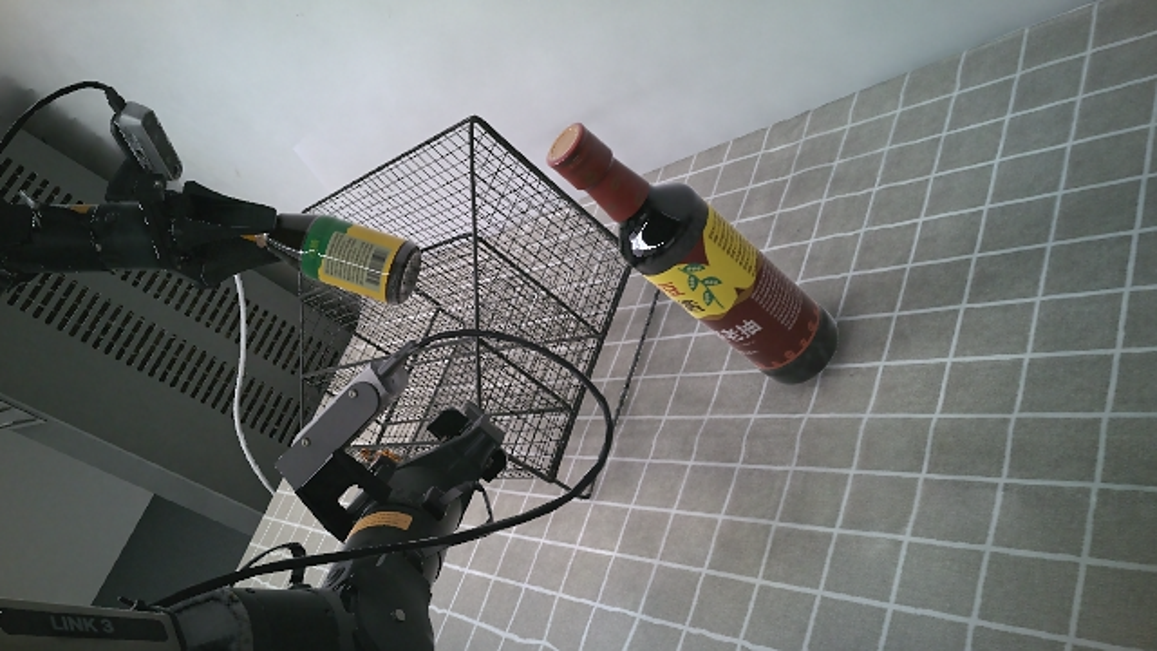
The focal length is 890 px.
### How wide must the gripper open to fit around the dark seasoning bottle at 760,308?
2.4 inches

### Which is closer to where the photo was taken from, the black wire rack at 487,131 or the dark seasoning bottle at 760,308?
the dark seasoning bottle

